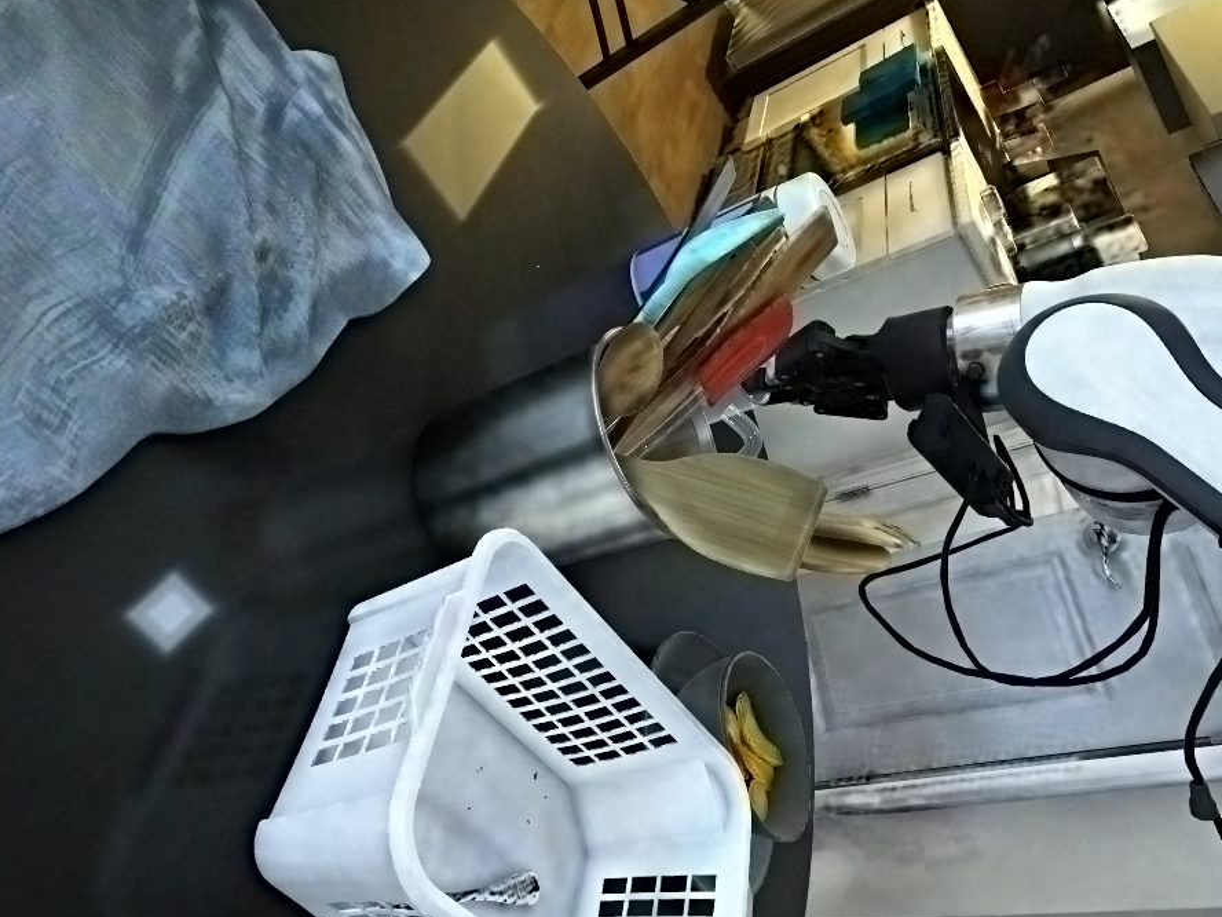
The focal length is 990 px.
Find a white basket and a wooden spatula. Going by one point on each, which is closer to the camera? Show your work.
White basket: pixel (409, 814), depth ≈ 41.3 cm
Wooden spatula: pixel (756, 508), depth ≈ 51.9 cm
Compare the depths: 41.3 < 51.9
Answer: white basket
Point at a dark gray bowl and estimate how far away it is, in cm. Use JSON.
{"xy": [771, 701], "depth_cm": 83.3}
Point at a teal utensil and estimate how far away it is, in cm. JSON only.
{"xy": [731, 236], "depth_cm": 54.8}
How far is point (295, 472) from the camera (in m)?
0.586
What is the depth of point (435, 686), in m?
0.455
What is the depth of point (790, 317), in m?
0.688
